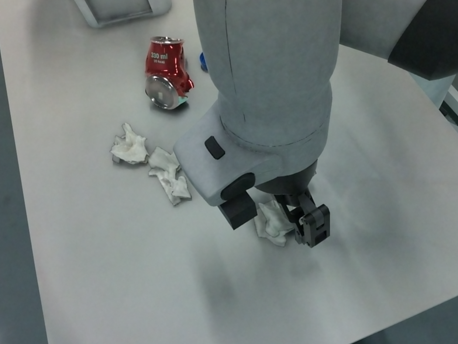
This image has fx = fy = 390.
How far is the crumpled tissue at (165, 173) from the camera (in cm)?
54.0
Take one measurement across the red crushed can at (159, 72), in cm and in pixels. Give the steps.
Real size ≈ 6.5 cm
Endpoints: (145, 73), (186, 71)
Size in pixels = √((186 − 145)² + (73 − 71)²) = 41 px
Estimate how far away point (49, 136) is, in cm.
60.6
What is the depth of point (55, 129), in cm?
61.0
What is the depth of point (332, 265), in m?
0.473
